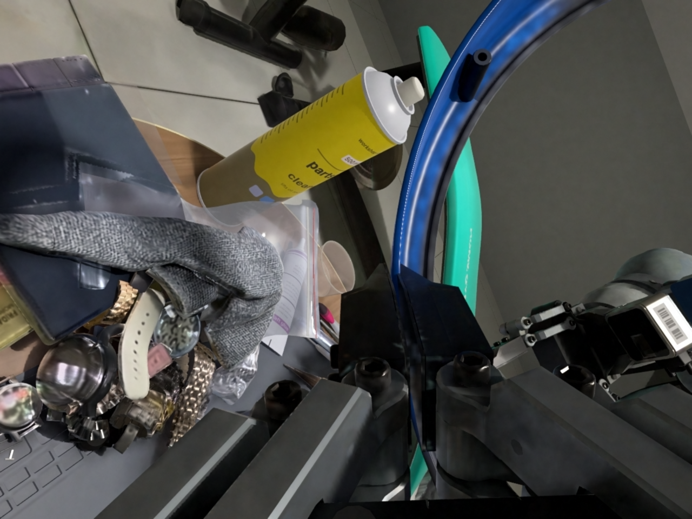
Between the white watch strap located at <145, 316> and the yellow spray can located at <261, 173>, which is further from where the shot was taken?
the yellow spray can
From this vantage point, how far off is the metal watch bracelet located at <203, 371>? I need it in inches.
around 13.5 in
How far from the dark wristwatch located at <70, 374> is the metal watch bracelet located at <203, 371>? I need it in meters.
around 0.098 m
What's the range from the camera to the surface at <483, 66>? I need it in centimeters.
around 12.5 cm
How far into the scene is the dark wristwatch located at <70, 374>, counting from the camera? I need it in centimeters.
around 26.2 cm
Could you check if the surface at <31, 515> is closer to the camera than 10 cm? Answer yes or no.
no
